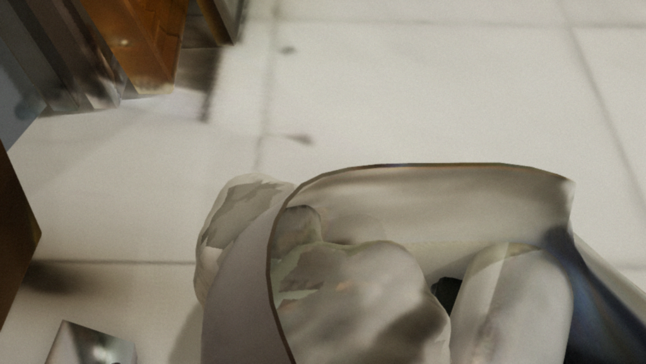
Depth to pixel (239,218), please. I need it in centimetres. No need to be exact.
37 centimetres
Given 50 centimetres, is pixel (529,178) nearer the camera than that?
yes
distance camera pixel (387,188)
I need it in centimetres. No need to be exact.
37 centimetres
the depth at pixel (560,222)? I need it in centimetres. No need to be exact.
39 centimetres
which one is more distant pixel (571,248) or pixel (303,345)
pixel (571,248)
Pixel (489,191) is how far from the camera? I need it in centimetres. No need to be exact.
38 centimetres
